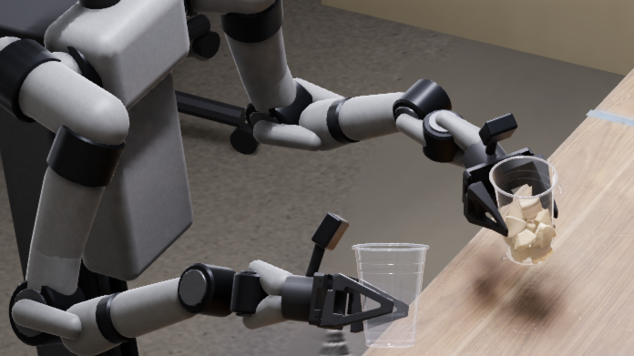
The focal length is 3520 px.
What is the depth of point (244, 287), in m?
4.42
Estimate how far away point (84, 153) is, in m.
4.53
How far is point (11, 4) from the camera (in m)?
4.79
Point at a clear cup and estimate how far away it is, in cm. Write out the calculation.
Location: (404, 279)
Endpoints: (390, 243), (390, 347)
Size in pixels = 347 - 243 = 104 px
Real size: about 12.8 cm
Depth = focal length * real size / size in pixels = 3520 * 12.8 / 104 = 433.2 cm
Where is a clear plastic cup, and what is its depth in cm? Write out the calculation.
Location: (526, 219)
Endpoints: (518, 155), (541, 257)
Size in pixels = sqrt((541 - 518)^2 + (257 - 155)^2) = 105 px
Real size: about 13.9 cm
Depth = focal length * real size / size in pixels = 3520 * 13.9 / 105 = 466.0 cm
